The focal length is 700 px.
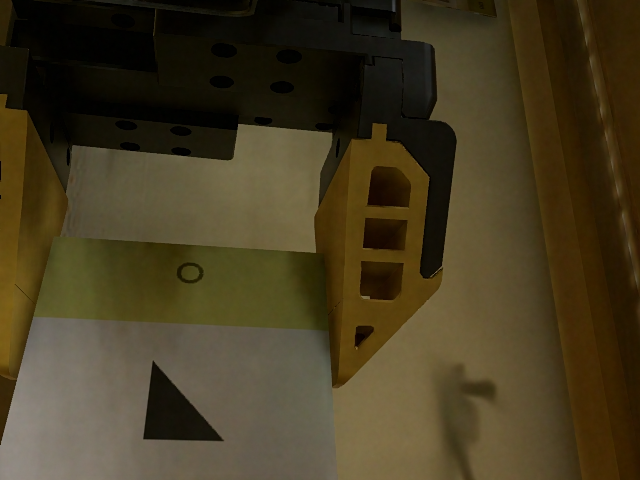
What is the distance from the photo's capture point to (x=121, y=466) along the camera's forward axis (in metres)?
0.153

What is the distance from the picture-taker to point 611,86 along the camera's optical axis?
1.065 feet

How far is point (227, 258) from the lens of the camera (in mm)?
194

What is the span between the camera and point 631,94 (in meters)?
0.306

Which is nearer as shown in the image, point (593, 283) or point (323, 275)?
point (323, 275)

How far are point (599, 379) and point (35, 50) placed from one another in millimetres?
264

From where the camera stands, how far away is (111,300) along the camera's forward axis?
18.0cm

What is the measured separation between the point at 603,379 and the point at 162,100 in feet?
0.747

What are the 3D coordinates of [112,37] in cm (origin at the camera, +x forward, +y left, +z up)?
(19.3, 5.7, 5.6)

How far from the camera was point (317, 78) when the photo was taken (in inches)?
7.24

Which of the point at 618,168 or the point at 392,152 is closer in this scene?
the point at 392,152

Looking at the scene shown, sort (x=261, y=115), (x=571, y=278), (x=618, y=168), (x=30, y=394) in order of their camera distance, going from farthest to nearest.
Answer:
(x=571, y=278) > (x=618, y=168) > (x=261, y=115) > (x=30, y=394)

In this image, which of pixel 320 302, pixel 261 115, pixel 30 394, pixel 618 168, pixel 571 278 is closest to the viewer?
pixel 30 394

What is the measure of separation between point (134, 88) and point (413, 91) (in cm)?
7.9

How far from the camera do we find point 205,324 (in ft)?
0.589

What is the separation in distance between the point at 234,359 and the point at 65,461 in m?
0.044

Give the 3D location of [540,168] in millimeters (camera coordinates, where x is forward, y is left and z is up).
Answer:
(386, -121, 39)

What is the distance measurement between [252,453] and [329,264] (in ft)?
0.185

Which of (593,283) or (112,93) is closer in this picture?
(112,93)

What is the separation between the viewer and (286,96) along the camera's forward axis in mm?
199

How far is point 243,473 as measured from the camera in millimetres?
157

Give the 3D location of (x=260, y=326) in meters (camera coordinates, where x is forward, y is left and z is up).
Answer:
(0.182, 0.015, -0.022)
